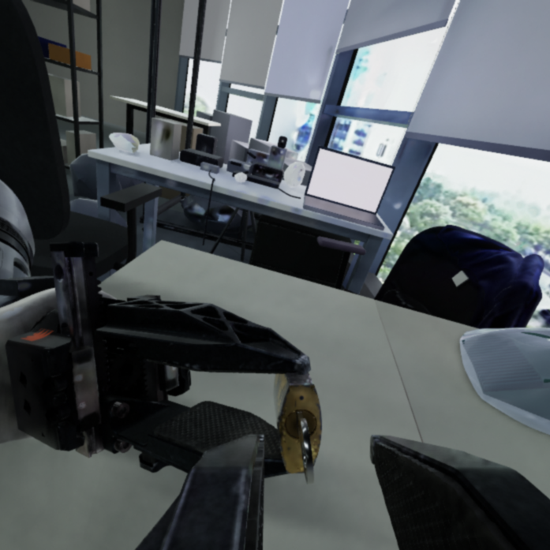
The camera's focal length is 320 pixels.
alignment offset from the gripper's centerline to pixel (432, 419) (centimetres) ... 16.5 right, 13.4 down
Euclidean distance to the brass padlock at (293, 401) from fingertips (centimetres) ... 1.6
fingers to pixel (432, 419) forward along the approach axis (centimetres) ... 26.7
